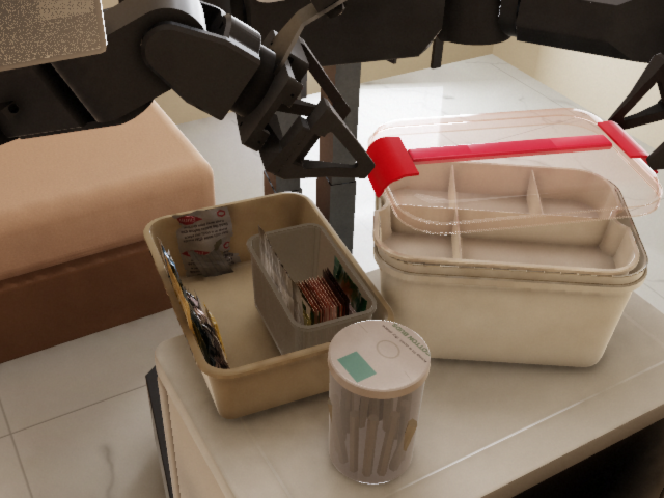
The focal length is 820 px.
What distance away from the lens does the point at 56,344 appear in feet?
7.338

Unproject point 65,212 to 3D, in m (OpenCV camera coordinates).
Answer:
(-0.666, -0.092, 2.045)

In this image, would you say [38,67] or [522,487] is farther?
[522,487]

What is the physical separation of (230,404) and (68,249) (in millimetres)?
1519

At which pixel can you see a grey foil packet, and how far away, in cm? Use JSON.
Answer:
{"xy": [210, 265], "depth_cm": 88.0}

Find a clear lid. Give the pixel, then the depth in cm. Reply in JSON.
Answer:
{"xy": [480, 162], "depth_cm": 72.0}

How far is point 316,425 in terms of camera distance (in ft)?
2.385

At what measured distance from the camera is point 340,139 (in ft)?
2.029

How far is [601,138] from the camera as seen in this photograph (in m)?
0.755

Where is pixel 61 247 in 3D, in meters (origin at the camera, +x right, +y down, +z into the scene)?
(-0.690, -0.004, 2.088)

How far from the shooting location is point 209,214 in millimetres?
857

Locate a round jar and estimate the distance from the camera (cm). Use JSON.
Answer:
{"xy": [360, 429], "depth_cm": 63.7}

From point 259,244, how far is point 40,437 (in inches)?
56.19

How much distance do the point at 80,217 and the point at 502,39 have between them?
130.2 centimetres

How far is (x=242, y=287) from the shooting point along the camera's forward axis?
87.3 centimetres

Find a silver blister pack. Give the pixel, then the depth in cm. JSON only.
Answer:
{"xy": [296, 292], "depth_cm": 71.9}

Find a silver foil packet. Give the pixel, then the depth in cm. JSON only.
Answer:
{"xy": [204, 227], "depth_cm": 86.0}

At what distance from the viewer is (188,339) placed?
70.1 centimetres

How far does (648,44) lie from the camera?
3.411 ft

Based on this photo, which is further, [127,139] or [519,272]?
[127,139]

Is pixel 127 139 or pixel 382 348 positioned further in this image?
pixel 127 139

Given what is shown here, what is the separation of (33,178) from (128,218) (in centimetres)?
25.8
